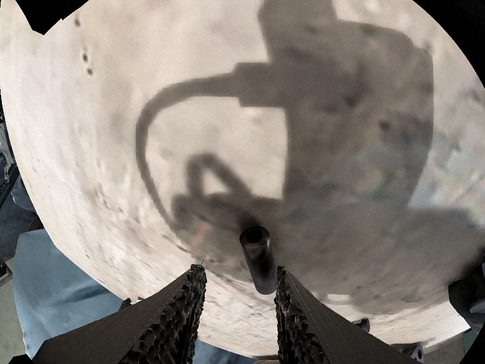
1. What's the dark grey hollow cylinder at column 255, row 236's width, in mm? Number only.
13
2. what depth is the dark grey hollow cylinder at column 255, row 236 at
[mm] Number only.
96
